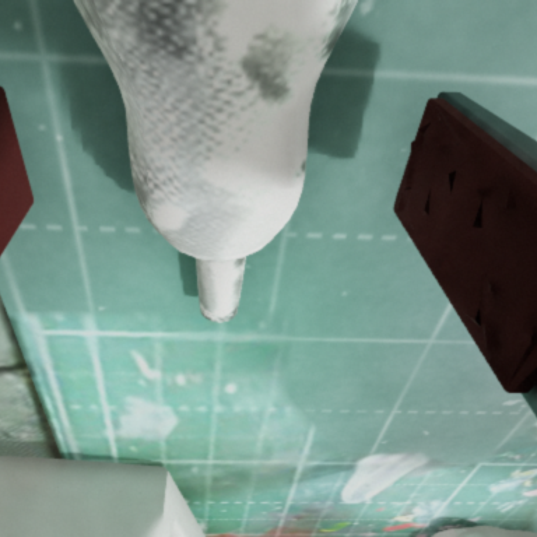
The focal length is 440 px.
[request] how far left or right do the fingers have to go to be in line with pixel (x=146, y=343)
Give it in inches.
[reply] 0.8 in left
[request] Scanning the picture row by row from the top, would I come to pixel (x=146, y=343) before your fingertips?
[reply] Nope
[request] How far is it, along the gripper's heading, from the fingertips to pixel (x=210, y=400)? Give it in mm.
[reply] 15 mm
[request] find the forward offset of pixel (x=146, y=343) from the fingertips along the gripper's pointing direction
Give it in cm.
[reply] 1.4 cm
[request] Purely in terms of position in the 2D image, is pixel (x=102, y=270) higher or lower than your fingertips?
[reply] Lower
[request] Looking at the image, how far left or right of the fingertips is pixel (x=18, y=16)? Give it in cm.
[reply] 3.4 cm left
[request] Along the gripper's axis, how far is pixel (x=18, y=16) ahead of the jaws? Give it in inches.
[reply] 0.5 in
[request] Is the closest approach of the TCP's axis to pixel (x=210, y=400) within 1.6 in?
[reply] Nope
